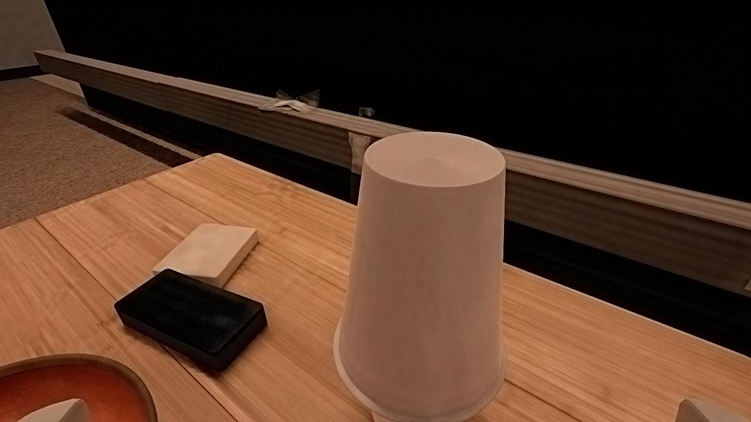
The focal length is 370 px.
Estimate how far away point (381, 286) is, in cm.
16.4
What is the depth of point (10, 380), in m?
0.259
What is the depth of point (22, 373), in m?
0.260
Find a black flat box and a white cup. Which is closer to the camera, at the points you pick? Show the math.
Black flat box: pixel (190, 320), depth ≈ 32.7 cm
White cup: pixel (433, 350), depth ≈ 16.9 cm
Compare the depths: 16.9 < 32.7
Answer: white cup
